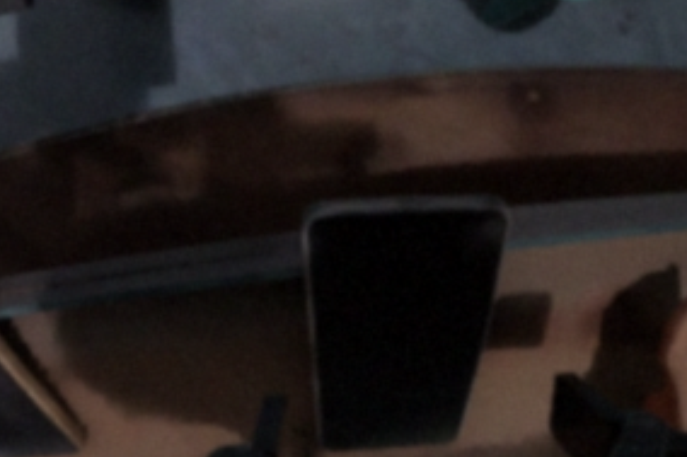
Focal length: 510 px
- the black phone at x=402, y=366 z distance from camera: 8.5 inches
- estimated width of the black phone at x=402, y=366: 2.9 inches
